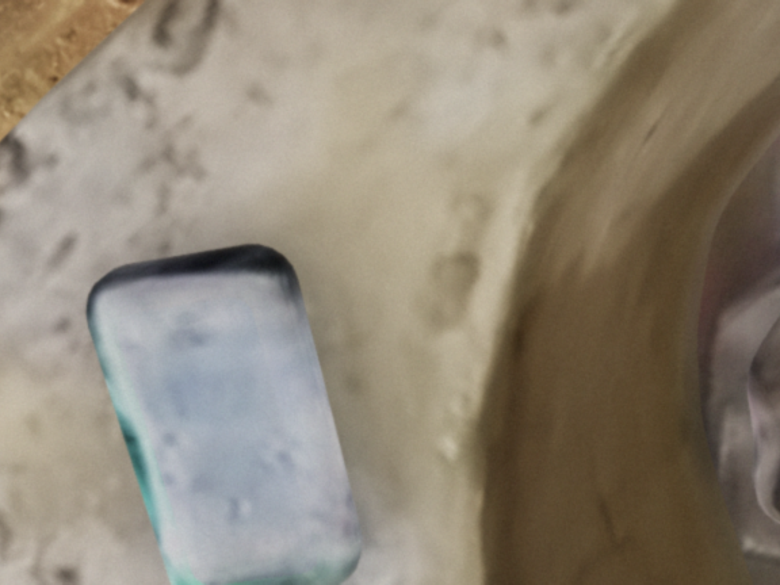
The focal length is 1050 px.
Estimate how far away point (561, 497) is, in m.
0.21
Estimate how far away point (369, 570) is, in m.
0.19
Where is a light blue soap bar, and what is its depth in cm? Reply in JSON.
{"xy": [215, 489], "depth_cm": 17.3}
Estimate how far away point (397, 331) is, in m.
0.18
